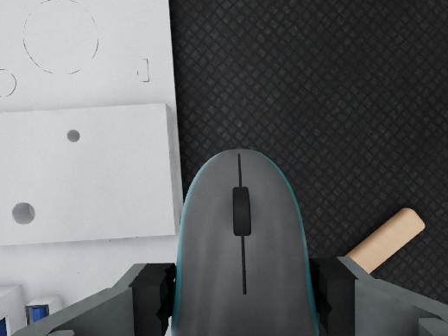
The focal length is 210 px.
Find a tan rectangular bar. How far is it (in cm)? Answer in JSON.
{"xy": [396, 231], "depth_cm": 17.9}
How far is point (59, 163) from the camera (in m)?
0.165
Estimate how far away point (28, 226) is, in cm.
16.7
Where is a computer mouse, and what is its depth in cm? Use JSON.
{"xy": [261, 303], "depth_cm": 5.9}
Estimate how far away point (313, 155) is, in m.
0.188
